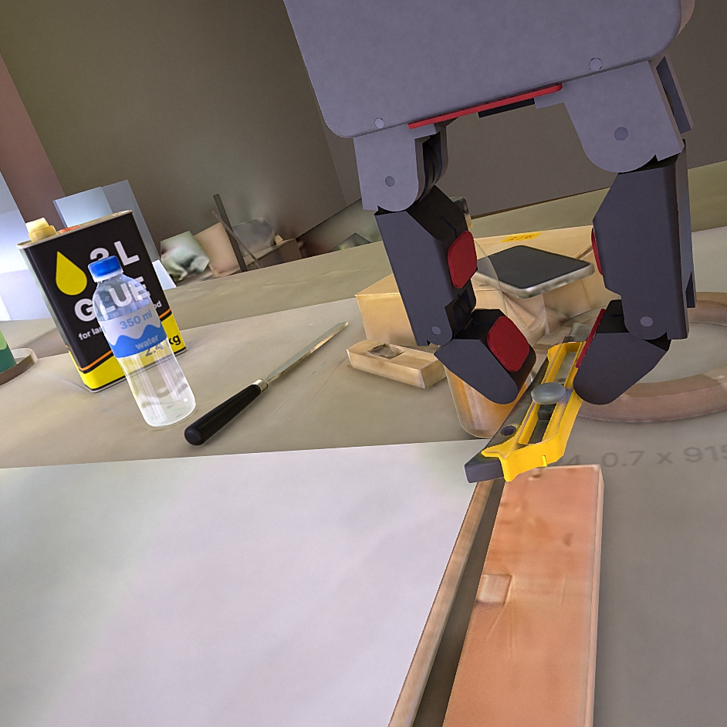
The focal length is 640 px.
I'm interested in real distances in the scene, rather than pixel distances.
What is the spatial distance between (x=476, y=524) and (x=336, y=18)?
0.306m

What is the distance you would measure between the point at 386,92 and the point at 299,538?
0.282m

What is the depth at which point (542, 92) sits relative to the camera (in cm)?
28.4

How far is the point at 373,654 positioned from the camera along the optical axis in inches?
12.60

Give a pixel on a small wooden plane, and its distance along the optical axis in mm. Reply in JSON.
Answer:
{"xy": [388, 359], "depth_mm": 695}

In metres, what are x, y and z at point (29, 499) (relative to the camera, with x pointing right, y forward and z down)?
(-0.328, 0.628, 0.134)

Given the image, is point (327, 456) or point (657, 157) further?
point (327, 456)

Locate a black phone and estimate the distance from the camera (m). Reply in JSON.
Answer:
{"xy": [530, 278], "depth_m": 0.620}

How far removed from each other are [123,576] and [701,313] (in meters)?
0.543

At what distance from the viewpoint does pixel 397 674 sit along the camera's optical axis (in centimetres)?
30.4

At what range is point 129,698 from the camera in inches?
13.46

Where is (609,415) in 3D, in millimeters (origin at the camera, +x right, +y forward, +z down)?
(188, 490, 40)

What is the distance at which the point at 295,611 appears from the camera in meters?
0.366

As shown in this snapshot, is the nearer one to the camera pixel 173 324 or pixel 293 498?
pixel 293 498

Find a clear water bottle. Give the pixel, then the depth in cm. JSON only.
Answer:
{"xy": [149, 366], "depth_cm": 74.2}

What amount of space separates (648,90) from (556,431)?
0.167 m

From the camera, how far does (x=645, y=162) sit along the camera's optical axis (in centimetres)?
28.3

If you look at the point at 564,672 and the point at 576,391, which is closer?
the point at 564,672

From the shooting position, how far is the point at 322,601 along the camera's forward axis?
1.204ft

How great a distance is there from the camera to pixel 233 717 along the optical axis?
0.310m
